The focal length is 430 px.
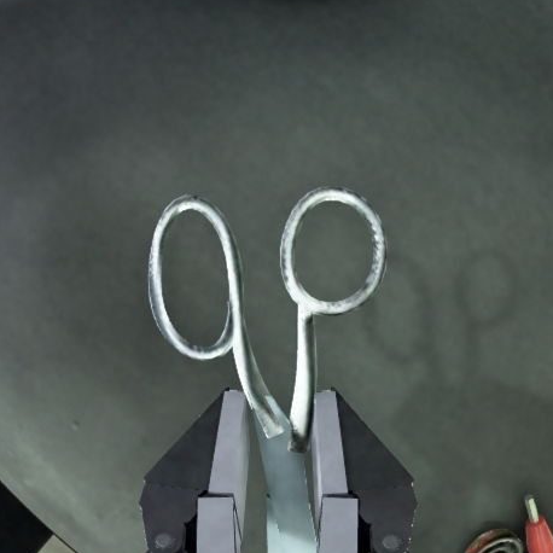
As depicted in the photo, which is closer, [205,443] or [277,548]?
[205,443]

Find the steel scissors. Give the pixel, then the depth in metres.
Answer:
[295, 533], 0.125 metres

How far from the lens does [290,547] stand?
126mm

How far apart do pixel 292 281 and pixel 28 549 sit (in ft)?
1.927

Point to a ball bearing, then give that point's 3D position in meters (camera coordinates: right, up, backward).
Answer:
(508,552), at (0.127, -0.162, -0.184)

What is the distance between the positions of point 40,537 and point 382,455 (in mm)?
603

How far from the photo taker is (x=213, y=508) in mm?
89

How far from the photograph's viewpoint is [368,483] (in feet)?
0.311

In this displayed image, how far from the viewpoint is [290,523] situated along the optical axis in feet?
0.411

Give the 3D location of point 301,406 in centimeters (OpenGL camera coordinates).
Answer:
(0.7, -3.8, -12.2)

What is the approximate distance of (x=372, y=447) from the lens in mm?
105

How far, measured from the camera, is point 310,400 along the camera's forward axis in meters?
0.122

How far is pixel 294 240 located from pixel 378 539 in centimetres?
8.2

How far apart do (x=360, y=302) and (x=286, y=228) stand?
0.030 m

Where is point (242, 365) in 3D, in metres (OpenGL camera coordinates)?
(-0.010, -0.026, -0.124)

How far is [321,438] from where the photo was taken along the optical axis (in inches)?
4.25

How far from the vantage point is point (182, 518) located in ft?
0.284
